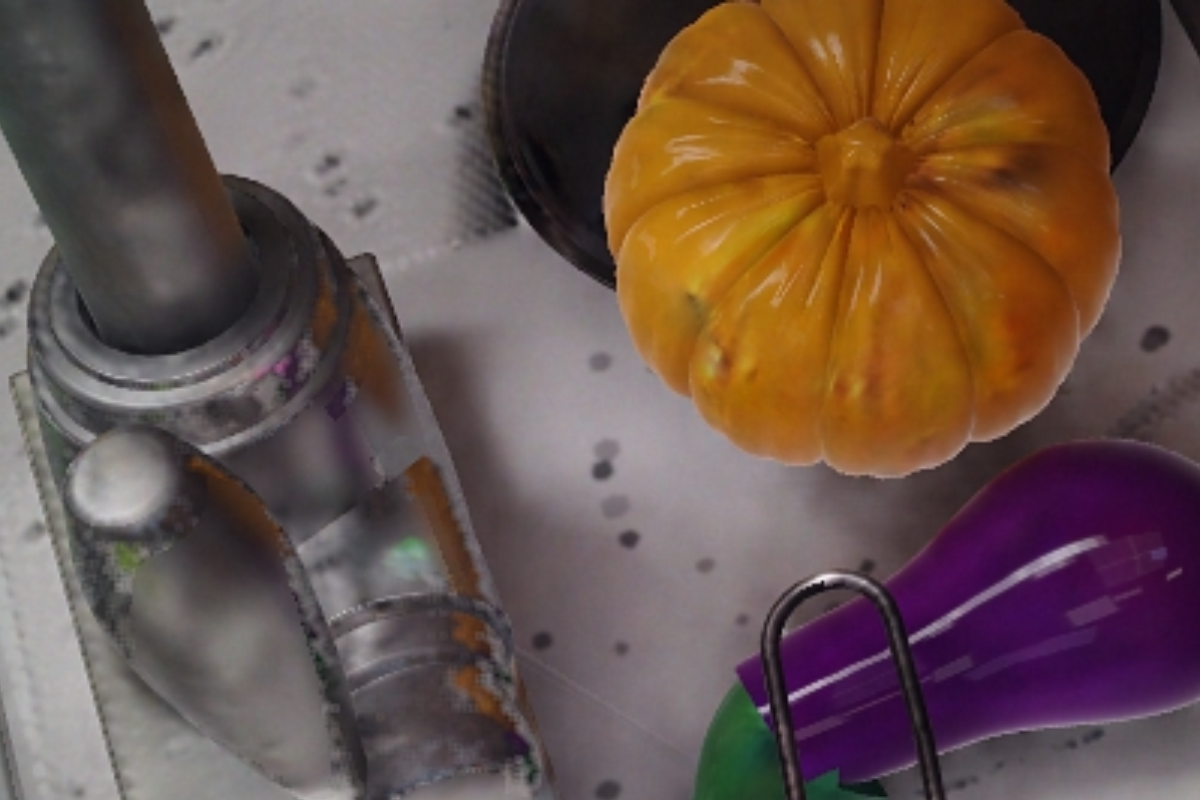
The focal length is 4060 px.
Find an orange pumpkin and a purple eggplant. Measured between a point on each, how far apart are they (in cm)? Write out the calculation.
Orange pumpkin: pixel (756, 218), depth ≈ 48.1 cm
Purple eggplant: pixel (1159, 566), depth ≈ 46.6 cm
Difference across the image ≈ 6.2 cm
Depth difference = 48.1 - 46.6 = 1.5 cm
Total distance = √(difference across the image² + depth difference²) = √(6.2² + 1.5²) = 6.4 cm
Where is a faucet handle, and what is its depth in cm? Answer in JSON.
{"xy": [257, 669], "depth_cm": 41.2}
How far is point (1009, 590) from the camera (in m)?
0.469
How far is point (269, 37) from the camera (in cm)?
57.4
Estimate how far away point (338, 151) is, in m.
0.561
